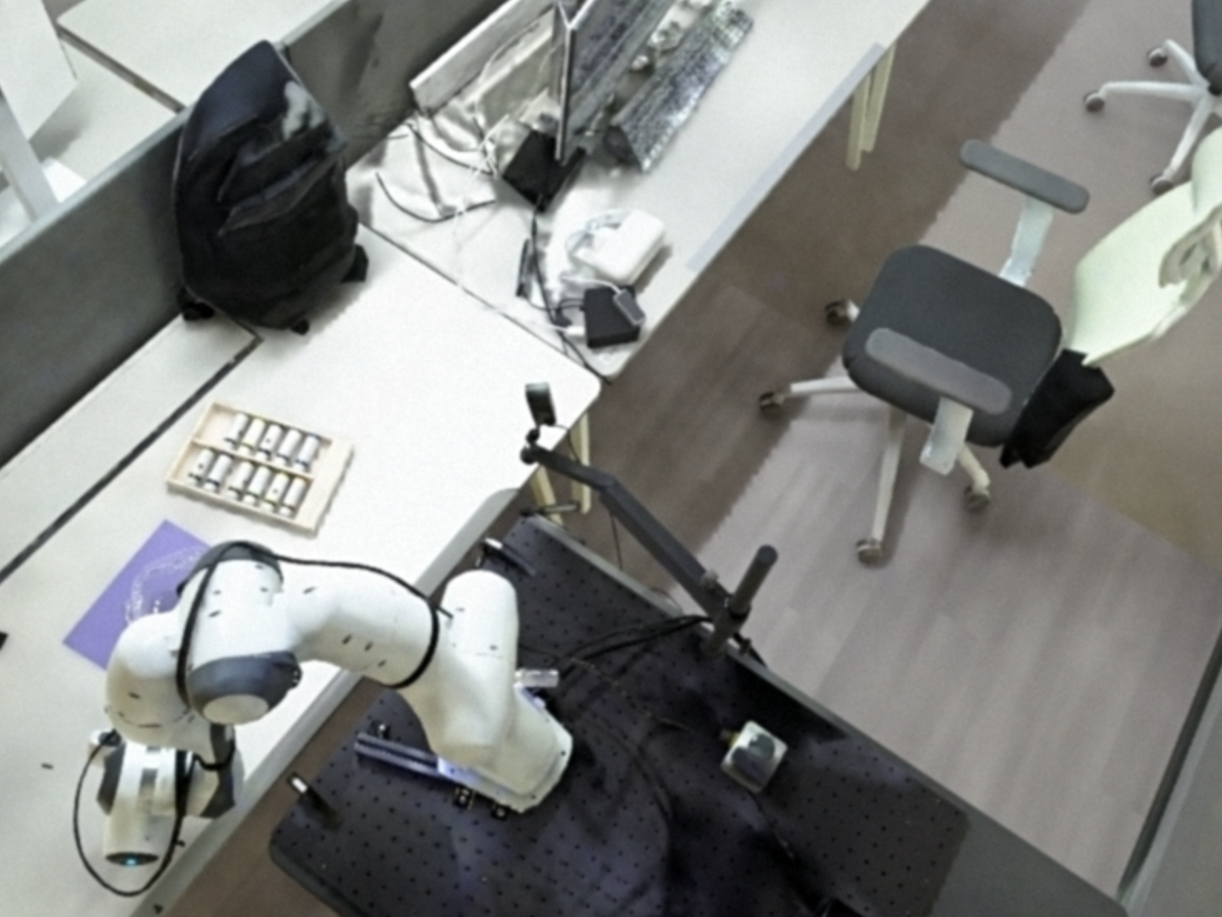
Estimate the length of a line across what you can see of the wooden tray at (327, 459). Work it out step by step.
True size ≈ 28.8 cm
Edge pixels: (187, 440), (333, 488)
Size in pixels = √((333 − 187)² + (488 − 440)²) = 154 px
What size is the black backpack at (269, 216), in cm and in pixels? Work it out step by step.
True size ≈ 54.8 cm
Edge pixels: (260, 40), (275, 329)
Size in pixels = √((275 − 260)² + (329 − 40)²) = 289 px
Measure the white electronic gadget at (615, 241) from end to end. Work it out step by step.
True size ≈ 18.5 cm
Edge pixels: (587, 276), (640, 210)
Size in pixels = √((640 − 587)² + (276 − 210)²) = 85 px
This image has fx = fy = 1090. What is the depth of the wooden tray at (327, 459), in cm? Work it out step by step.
Distance from the camera = focal length × true size ÷ size in pixels = 1090 × 28.8 ÷ 154 = 203.8 cm
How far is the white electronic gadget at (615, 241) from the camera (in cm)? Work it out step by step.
Distance from the camera = focal length × true size ÷ size in pixels = 1090 × 18.5 ÷ 85 = 237.2 cm
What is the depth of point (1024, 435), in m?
2.42
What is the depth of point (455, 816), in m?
1.71
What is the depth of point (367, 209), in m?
2.36
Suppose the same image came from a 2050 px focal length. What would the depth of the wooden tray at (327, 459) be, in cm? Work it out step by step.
Distance from the camera = focal length × true size ÷ size in pixels = 2050 × 28.8 ÷ 154 = 383.4 cm
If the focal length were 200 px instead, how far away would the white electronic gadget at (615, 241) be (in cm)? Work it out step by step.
Distance from the camera = focal length × true size ÷ size in pixels = 200 × 18.5 ÷ 85 = 43.5 cm
